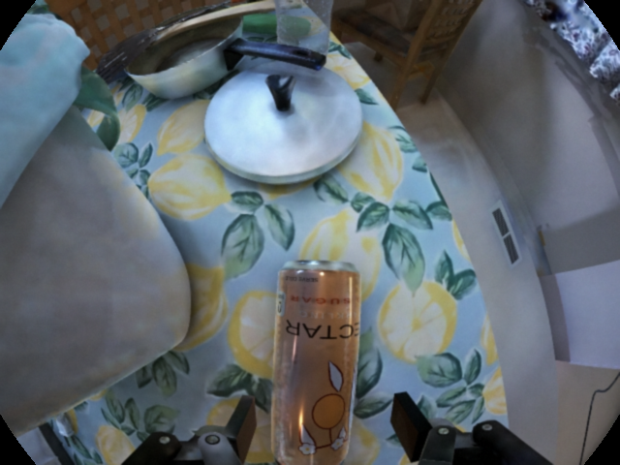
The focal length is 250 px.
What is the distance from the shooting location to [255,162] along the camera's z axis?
194 millimetres

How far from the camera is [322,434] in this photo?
0.380ft

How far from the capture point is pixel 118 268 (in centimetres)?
9.2

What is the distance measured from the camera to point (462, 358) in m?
0.18

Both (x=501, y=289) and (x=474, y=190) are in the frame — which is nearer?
(x=501, y=289)

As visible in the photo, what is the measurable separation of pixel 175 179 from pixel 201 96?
0.364 feet

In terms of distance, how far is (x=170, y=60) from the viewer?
0.850 feet

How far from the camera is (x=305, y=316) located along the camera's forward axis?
0.14 m

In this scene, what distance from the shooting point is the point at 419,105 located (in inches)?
46.51

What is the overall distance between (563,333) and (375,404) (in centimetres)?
155.0

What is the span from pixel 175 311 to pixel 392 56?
3.575 feet

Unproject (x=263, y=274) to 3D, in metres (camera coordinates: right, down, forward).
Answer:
(-0.037, 0.034, 0.195)

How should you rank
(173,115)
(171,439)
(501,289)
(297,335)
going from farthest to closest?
(501,289) > (173,115) > (297,335) > (171,439)

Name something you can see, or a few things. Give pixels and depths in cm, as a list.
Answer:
- round grey lid [299,125]: 20.2 cm
- chair [413,51]: 69.4 cm

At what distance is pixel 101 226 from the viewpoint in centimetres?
8.4

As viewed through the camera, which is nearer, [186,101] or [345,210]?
[345,210]

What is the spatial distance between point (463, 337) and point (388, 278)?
0.319ft

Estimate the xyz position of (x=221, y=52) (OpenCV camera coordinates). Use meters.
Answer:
(-0.095, -0.192, 0.204)
